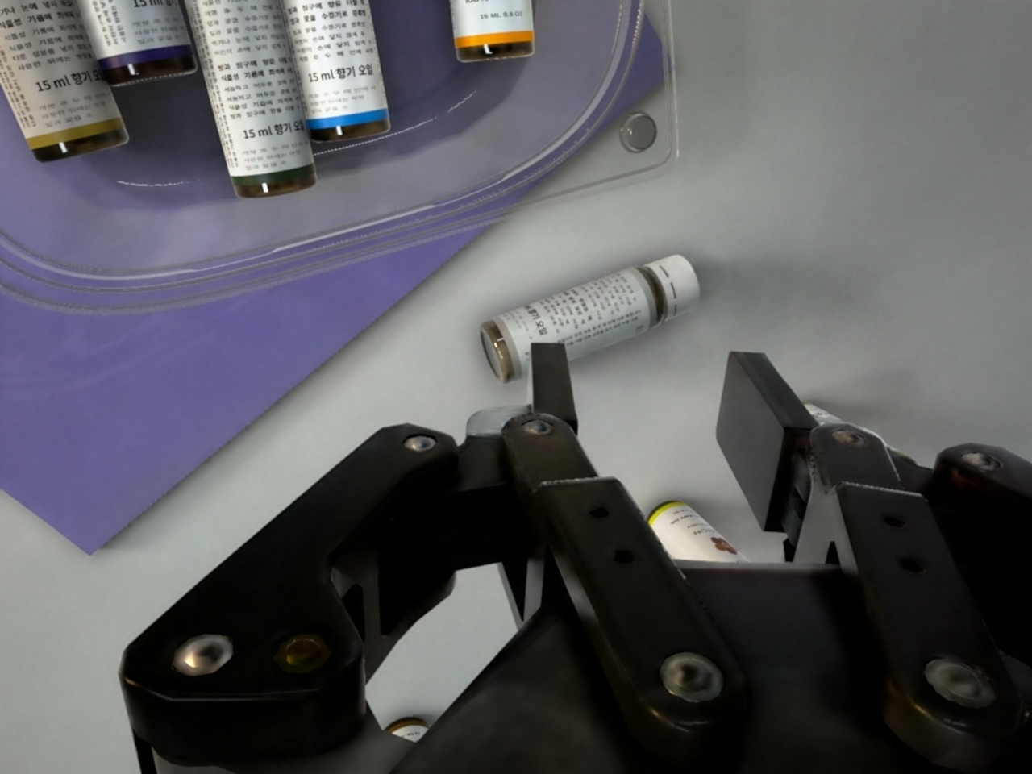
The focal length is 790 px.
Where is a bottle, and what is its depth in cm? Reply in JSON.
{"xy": [270, 130], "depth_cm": 21.3}
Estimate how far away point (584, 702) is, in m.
0.079
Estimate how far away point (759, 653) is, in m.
0.085
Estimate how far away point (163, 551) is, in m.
0.272
